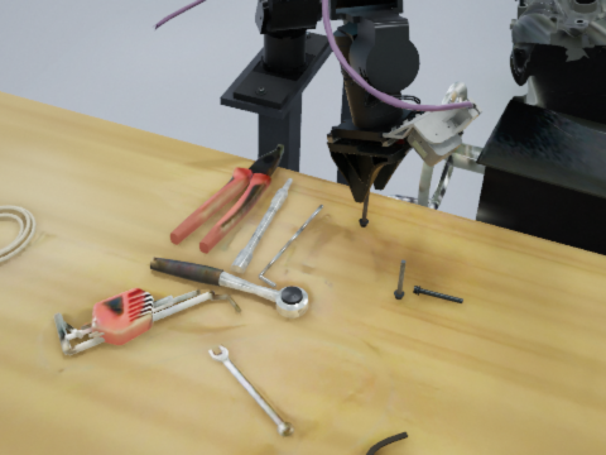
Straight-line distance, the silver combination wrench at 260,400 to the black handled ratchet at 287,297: 13.3 cm.
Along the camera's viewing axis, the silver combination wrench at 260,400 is 97.4 cm out.
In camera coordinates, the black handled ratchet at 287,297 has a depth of 106.2 cm.
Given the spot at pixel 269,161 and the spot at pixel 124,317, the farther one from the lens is the spot at pixel 269,161.
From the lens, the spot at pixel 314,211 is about 120.4 cm away.
